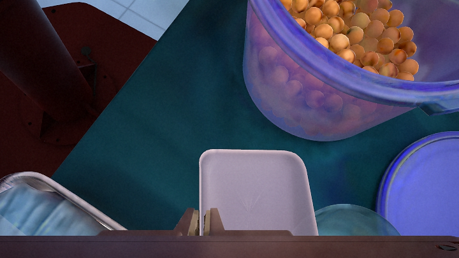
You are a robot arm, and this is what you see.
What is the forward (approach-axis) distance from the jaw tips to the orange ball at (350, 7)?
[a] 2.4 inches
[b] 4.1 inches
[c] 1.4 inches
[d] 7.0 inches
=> d
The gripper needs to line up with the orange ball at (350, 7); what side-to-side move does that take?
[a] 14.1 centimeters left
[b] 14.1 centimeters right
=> b
